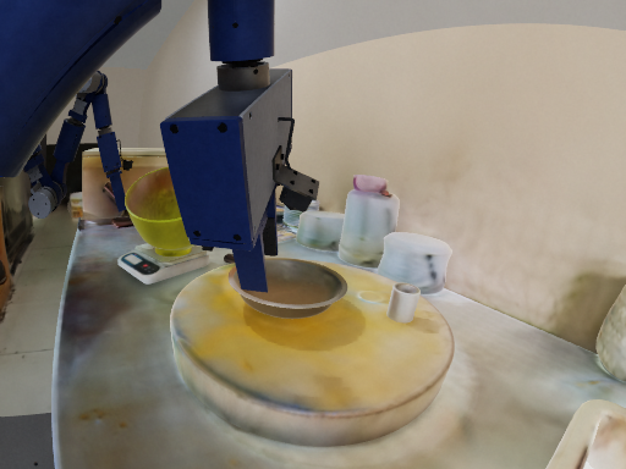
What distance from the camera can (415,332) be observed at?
1.289 feet

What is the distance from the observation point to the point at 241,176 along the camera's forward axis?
14.9 cm

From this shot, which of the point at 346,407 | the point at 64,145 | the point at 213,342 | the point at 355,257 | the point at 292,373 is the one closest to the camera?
the point at 346,407

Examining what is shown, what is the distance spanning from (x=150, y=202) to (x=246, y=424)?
1.909ft

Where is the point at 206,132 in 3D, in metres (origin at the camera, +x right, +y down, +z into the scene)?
(-0.052, -0.049, 0.134)

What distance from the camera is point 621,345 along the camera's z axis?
30.7 centimetres

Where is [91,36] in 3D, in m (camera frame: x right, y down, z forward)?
(-0.073, -0.065, 0.065)

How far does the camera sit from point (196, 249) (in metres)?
0.663

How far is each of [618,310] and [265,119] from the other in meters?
0.657

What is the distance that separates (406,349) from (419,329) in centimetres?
6.4

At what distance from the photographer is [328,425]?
0.794ft

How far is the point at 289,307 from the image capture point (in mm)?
347

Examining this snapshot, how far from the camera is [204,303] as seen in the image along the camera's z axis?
1.328 ft

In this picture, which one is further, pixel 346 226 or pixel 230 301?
pixel 346 226

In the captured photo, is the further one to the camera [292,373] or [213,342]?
[213,342]

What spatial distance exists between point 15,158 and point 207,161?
0.093 metres

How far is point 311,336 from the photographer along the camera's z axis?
36.4 cm
